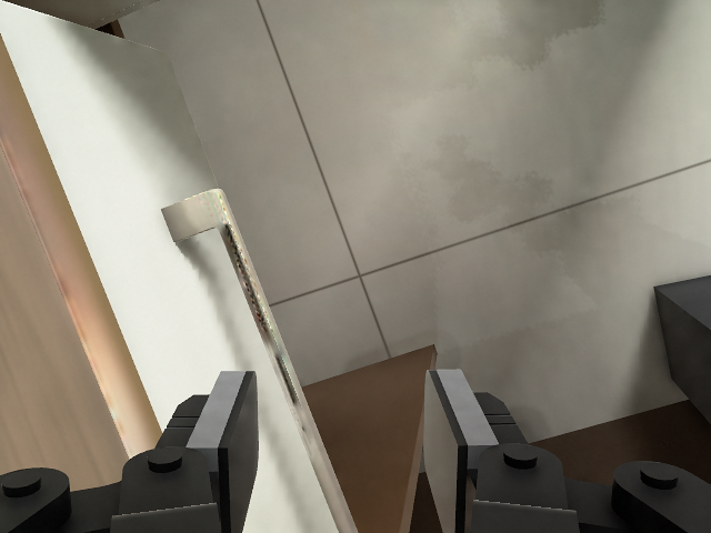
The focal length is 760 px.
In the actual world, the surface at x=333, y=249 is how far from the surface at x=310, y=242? 37 mm
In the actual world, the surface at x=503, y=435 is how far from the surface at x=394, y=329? 1015 mm
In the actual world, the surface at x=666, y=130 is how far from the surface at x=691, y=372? 335 mm
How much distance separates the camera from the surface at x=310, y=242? 1138 mm
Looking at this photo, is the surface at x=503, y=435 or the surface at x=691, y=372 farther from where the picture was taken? the surface at x=691, y=372
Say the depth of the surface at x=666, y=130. 1050 mm
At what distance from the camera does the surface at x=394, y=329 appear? 1143 mm
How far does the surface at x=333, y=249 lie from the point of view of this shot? 1135 mm
